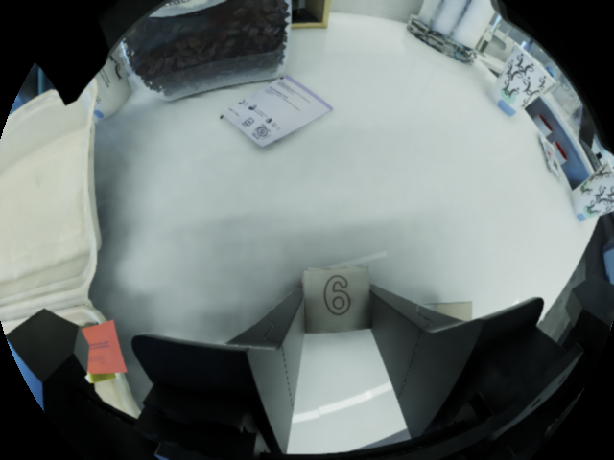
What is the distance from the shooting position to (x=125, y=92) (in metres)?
0.17

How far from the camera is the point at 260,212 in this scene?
137 millimetres

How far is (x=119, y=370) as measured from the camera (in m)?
0.07

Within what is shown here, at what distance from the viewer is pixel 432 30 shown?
0.24m

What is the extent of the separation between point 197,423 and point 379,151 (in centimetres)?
18.4

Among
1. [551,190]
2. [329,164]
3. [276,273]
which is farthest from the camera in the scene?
[551,190]

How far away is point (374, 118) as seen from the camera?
173mm

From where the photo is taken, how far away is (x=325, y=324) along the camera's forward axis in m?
0.09

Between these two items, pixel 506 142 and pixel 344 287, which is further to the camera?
pixel 506 142

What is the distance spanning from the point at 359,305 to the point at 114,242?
0.568 ft

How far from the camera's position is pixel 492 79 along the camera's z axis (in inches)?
10.81

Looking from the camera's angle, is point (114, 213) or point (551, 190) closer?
point (114, 213)

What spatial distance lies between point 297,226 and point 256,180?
0.142 ft

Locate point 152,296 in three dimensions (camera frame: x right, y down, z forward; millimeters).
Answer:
(-100, 43, 114)

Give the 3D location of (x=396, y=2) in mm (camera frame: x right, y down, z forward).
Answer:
(195, -494, 264)

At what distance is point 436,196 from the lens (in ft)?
0.49

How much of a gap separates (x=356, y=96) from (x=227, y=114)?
12.1 centimetres
